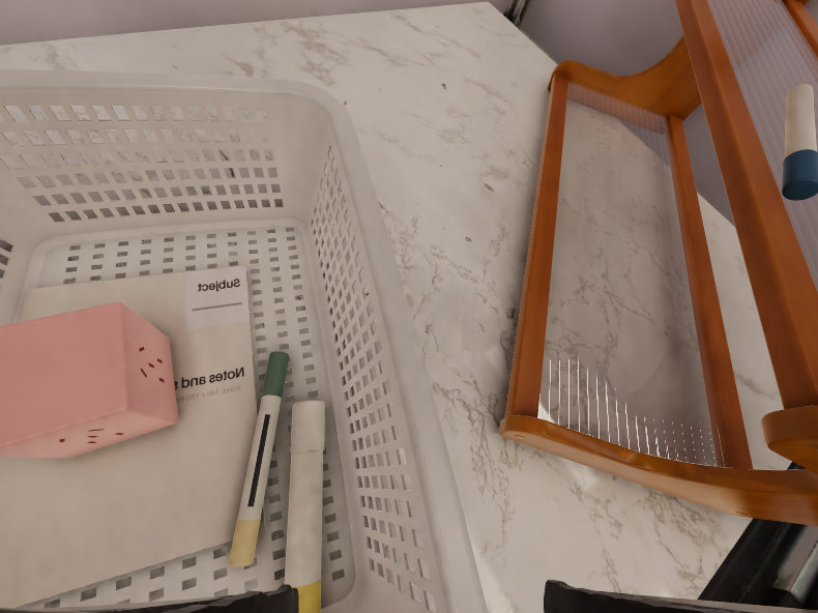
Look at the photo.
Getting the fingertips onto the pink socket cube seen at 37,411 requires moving 167 mm to the left, 5 mm up and 79 mm forward.
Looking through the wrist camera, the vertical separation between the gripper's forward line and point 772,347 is 38 mm up.
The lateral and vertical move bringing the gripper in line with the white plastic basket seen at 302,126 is 71 mm to the left and 174 mm up.
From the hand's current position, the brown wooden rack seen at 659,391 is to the right.
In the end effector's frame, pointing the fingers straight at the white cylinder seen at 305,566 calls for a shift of 54 mm to the left and 88 mm down.
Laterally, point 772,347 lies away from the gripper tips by 146 mm to the right.
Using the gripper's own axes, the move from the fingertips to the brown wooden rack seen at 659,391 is 204 mm to the right, 23 mm down and 192 mm forward.
